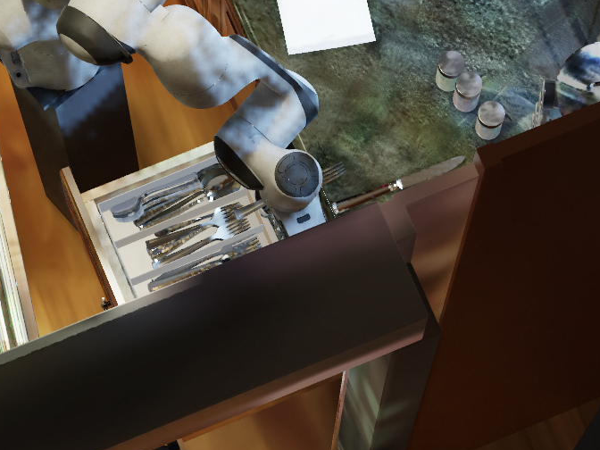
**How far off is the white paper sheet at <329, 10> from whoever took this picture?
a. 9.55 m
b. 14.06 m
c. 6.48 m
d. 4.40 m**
d.

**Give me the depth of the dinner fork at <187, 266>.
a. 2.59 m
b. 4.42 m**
b.

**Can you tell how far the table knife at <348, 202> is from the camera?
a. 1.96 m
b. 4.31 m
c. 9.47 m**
b.

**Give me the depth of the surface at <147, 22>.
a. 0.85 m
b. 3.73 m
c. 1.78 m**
b.

